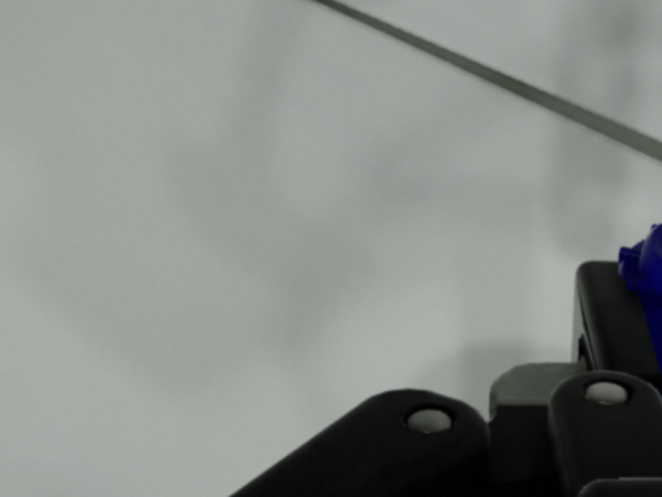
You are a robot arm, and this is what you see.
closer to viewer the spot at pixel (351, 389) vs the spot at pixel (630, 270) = The spot at pixel (630, 270).
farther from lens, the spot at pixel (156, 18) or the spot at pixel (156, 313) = The spot at pixel (156, 313).
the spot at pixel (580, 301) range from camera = 153 mm.
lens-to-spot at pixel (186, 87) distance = 308 mm.
